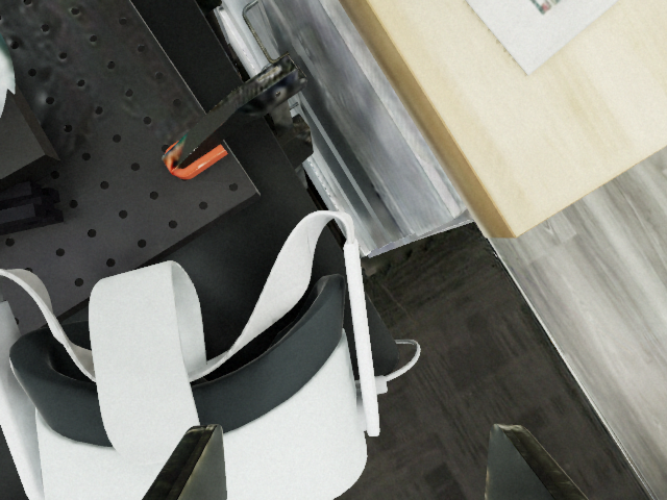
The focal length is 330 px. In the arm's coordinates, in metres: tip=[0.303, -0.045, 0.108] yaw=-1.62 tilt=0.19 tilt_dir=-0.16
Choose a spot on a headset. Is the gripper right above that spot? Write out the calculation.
Headset: at (54, 414)
Going straight down, the gripper lands at: (337, 350)
Offset right in the image ≈ -0.131 m
Offset up in the image ≈ -0.025 m
Image right, in the arm's axes = (cos(yaw), sin(yaw)) = (cos(-1.62), sin(-1.62)) = (-0.049, -0.999)
Image up, in the arm's axes = (-sin(yaw), cos(yaw)) = (0.999, -0.049)
Move = offset right * image right + offset up * image up = -0.131 * (-0.049, -0.999) + (-0.025) * (0.999, -0.049) = (-0.019, 0.132) m
Goal = tip + move = (0.303, -0.045) + (-0.019, 0.132) = (0.284, 0.087) m
Distance to move = sqrt((-0.019)^2 + 0.132^2) = 0.133 m
Lined up (within 0.02 m)? 0.133 >= 0.02, so no
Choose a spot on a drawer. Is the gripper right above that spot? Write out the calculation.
Drawer: at (354, 97)
Going straight down, the gripper lands at: (337, 350)
Offset right in the image ≈ 0.024 m
Offset up in the image ≈ 0.225 m
Image right, in the arm's axes = (cos(yaw), sin(yaw)) = (cos(-1.62), sin(-1.62)) = (-0.049, -0.999)
Image up, in the arm's axes = (-sin(yaw), cos(yaw)) = (0.999, -0.049)
Move = offset right * image right + offset up * image up = 0.024 * (-0.049, -0.999) + 0.225 * (0.999, -0.049) = (0.224, -0.035) m
Goal = tip + move = (0.303, -0.045) + (0.224, -0.035) = (0.527, -0.080) m
Distance to move = sqrt(0.224^2 + (-0.035)^2) = 0.227 m
Lined up (within 0.02 m)? 0.227 >= 0.02, so no
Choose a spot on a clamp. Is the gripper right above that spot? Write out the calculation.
Clamp: at (240, 100)
Going straight down, the gripper lands at: (337, 350)
Offset right in the image ≈ -0.061 m
Offset up in the image ≈ 0.150 m
Image right, in the arm's axes = (cos(yaw), sin(yaw)) = (cos(-1.62), sin(-1.62)) = (-0.049, -0.999)
Image up, in the arm's axes = (-sin(yaw), cos(yaw)) = (0.999, -0.049)
Move = offset right * image right + offset up * image up = -0.061 * (-0.049, -0.999) + 0.150 * (0.999, -0.049) = (0.153, 0.054) m
Goal = tip + move = (0.303, -0.045) + (0.153, 0.054) = (0.456, 0.009) m
Distance to move = sqrt(0.153^2 + 0.054^2) = 0.162 m
Lined up (within 0.02 m)? 0.162 >= 0.02, so no
